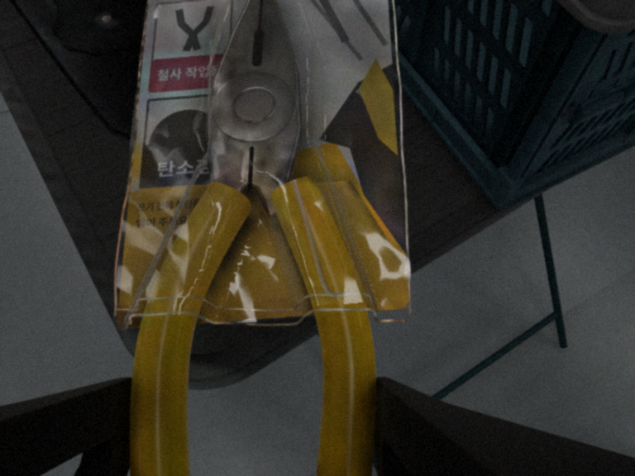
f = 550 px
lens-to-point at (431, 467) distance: 68 mm
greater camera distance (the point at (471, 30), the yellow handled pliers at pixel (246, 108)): The point at (471, 30)
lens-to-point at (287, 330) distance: 258 mm
